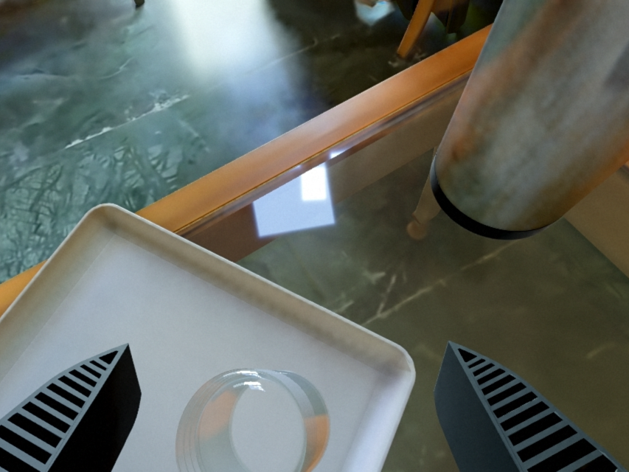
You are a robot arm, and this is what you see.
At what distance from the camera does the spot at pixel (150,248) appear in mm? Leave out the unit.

305

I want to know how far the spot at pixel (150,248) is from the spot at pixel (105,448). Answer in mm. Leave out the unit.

225

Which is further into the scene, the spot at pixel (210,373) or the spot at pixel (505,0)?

spot at pixel (210,373)

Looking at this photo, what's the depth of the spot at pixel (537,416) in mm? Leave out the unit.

93

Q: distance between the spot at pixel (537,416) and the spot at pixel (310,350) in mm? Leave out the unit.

189

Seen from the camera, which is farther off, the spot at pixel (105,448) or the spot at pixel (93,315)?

spot at pixel (93,315)

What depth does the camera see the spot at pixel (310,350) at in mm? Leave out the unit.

269

